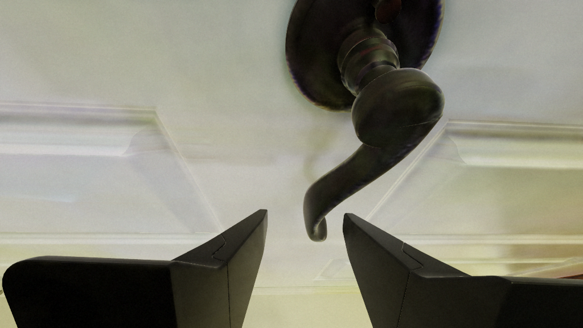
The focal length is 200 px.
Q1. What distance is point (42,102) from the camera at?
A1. 4.4 inches

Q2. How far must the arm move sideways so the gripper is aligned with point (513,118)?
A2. right: 5.1 inches

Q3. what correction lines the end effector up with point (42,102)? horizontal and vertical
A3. left: 5.7 inches, then up: 2.4 inches

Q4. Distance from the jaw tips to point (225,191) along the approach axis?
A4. 3.1 inches

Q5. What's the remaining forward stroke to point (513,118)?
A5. 1.3 inches

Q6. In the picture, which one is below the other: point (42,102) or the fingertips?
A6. the fingertips

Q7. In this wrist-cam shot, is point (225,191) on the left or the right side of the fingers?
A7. left

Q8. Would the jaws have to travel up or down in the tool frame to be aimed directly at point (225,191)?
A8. down

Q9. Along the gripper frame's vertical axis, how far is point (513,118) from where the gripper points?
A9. up: 2.0 inches

